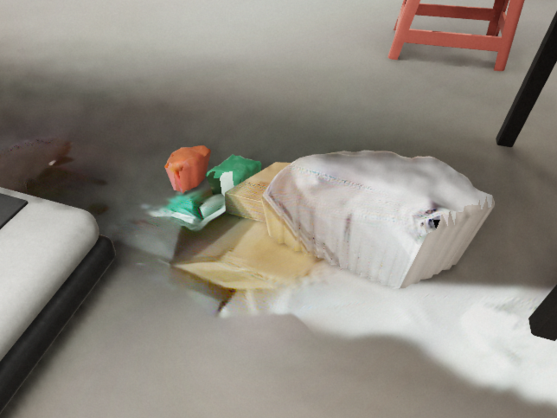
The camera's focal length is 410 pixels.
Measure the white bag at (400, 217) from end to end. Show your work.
Real span ≈ 39.6 cm
Endpoints: (280, 171), (468, 244)
Span in pixels = √((468 - 280)² + (244 - 171)²) = 202 px
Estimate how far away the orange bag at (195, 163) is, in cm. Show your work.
Real span ≈ 12.4 cm
Endpoints: (168, 177), (210, 156)
Span in pixels = √((210 - 168)² + (177 - 156)²) = 47 px
Depth = focal length · real span / span in pixels = 410 · 12.4 / 47 = 108.2 cm
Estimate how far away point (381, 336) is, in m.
0.756
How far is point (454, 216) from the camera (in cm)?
71.2
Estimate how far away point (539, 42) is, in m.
1.701
